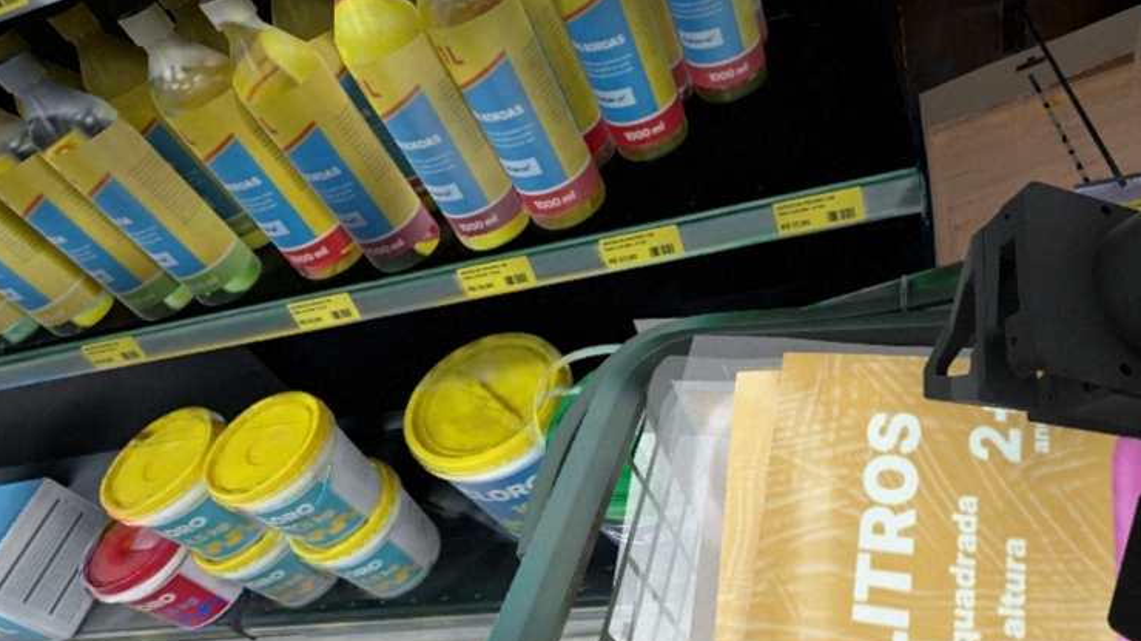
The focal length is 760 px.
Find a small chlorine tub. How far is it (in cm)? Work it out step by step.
Pixel: (259, 472)
Edges: (240, 415), (342, 542)
Size in the image = sqrt((342 - 240)^2 + (542 - 415)^2) = 163 px
Real size: about 25.2 cm
Depth = focal length * real size / size in the image = 760 * 25.2 / 163 = 117.5 cm
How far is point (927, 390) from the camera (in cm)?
31.9
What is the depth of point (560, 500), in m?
0.39
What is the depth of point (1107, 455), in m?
0.34
